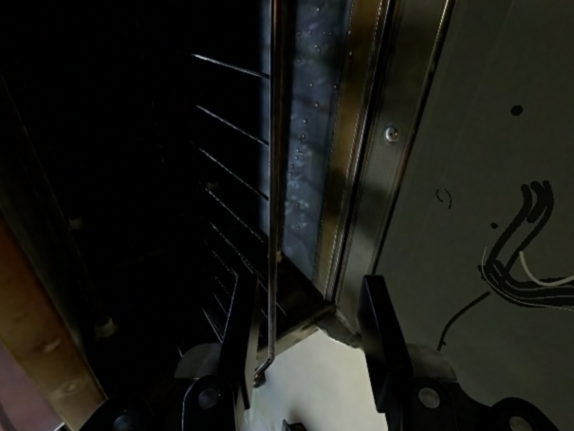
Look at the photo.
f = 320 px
1. which is nearer, pixel (x=28, y=96) or pixel (x=38, y=110)
pixel (x=28, y=96)
2. camera to pixel (x=80, y=91) distance pls
Use millimetres.
330 mm
3. Compare the depth of pixel (x=39, y=324) and pixel (x=405, y=18); which is closer to the camera?
pixel (x=39, y=324)
4. Is pixel (x=83, y=336) in excess of 200 mm from the lens?
yep
5. What's the depth to pixel (x=447, y=18), in millimetres?
135 mm
6. What's the spatial distance between pixel (x=405, y=18) and pixel (x=28, y=96), in millimetres?
288 mm
